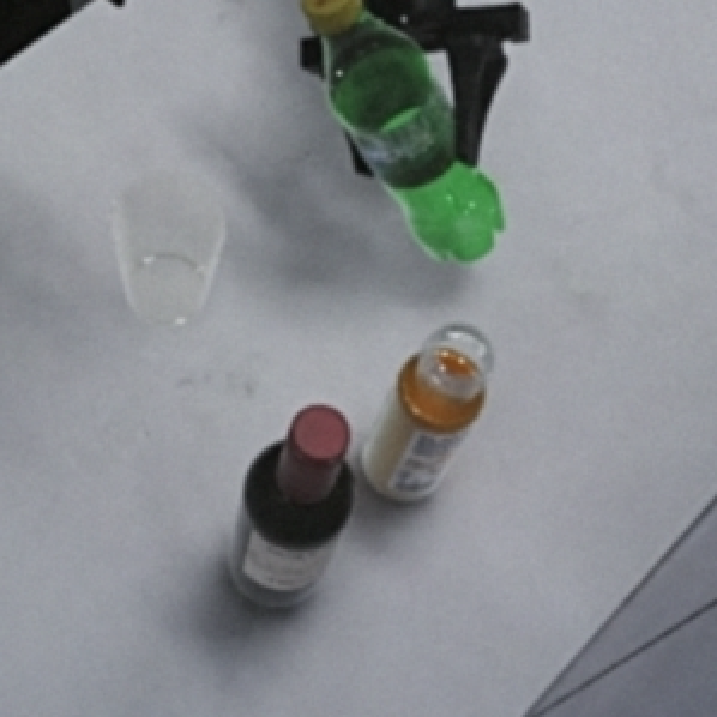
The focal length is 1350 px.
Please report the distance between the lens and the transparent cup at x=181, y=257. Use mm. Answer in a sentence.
The depth is 930 mm.
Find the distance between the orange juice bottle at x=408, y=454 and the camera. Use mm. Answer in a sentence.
That's 811 mm.
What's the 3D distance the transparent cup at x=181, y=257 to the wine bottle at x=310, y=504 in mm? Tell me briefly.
Just about 290 mm.
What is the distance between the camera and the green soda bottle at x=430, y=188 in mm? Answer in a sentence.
The camera is 828 mm from the green soda bottle at x=430, y=188.
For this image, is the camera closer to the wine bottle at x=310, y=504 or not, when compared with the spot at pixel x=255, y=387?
Yes
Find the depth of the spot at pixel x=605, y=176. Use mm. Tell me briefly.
1012 mm, roughly.
